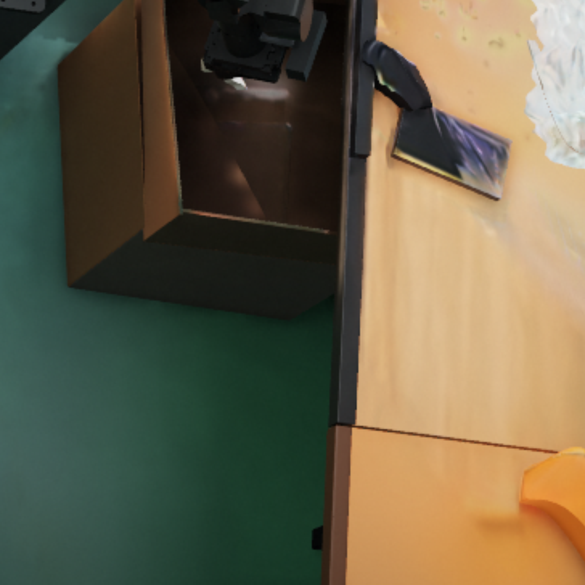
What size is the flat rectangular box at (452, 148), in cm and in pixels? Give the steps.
Physical span ≈ 16.0 cm
Edges: (397, 125), (505, 171)
Apparent span = √((505 − 397)² + (171 − 125)²) = 117 px
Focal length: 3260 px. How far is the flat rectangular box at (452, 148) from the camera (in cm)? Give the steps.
Depth = focal length × physical span ÷ apparent span = 3260 × 16.0 ÷ 117 = 445.8 cm
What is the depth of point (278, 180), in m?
4.407
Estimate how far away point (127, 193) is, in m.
4.393
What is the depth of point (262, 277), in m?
4.527
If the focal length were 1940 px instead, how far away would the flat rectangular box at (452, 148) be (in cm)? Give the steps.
Depth = focal length × physical span ÷ apparent span = 1940 × 16.0 ÷ 117 = 265.3 cm
